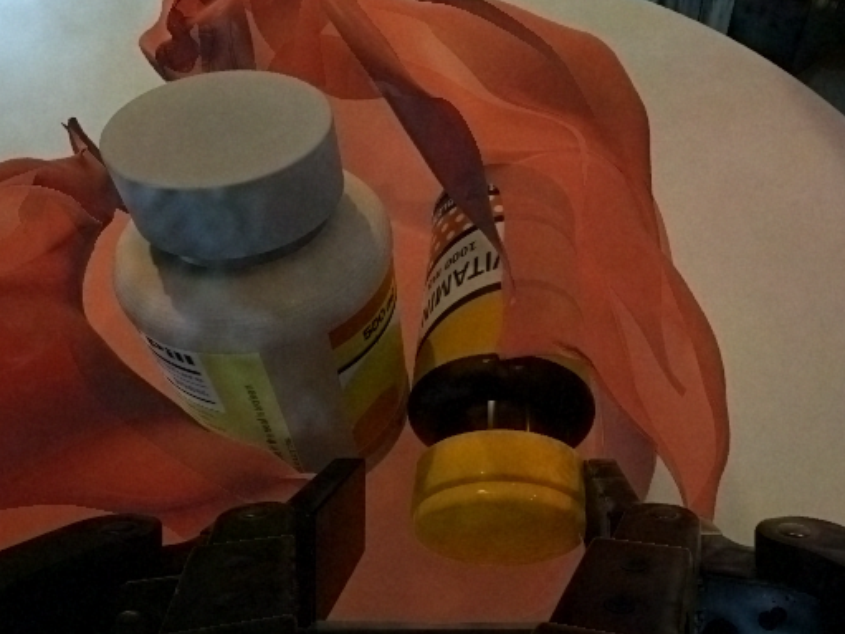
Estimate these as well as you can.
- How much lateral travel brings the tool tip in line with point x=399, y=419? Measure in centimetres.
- 2.2 centimetres to the left
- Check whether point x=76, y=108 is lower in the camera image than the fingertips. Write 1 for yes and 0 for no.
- 0
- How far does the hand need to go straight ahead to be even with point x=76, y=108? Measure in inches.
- approximately 8.3 inches
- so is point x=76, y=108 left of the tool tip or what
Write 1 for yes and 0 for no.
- 1
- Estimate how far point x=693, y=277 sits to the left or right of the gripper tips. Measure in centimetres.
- 8.2 centimetres to the right
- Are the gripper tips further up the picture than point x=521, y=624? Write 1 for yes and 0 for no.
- 1
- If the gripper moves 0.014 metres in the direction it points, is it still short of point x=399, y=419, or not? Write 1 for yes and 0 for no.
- 1
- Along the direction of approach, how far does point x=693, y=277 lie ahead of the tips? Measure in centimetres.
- approximately 10.4 centimetres
